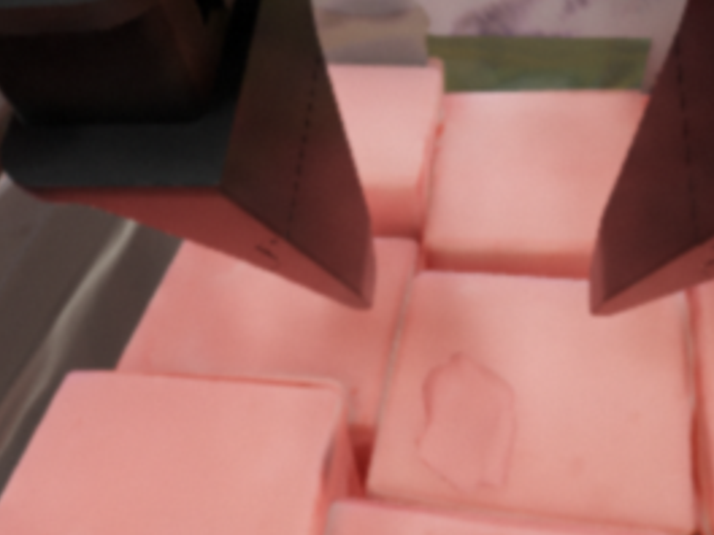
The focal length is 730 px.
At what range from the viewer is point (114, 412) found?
0.686 feet

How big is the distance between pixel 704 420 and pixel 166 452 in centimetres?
14.8

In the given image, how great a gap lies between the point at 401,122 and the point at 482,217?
0.173 feet

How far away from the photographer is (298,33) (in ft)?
0.37

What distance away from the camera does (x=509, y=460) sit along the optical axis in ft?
0.65

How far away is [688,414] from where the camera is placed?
201 mm

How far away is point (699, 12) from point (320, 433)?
0.13 meters

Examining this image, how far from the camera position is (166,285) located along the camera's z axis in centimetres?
26.5

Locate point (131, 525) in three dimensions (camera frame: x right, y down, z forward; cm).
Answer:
(-5.9, 6.8, 17.9)

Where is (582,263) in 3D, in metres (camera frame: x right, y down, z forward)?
(0.079, 0.002, 0.258)

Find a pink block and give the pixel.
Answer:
(147, 476)

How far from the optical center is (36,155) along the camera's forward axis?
0.09 m

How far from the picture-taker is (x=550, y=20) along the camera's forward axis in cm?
29.7

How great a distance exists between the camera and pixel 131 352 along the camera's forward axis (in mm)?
242

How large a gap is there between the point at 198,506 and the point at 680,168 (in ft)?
0.46
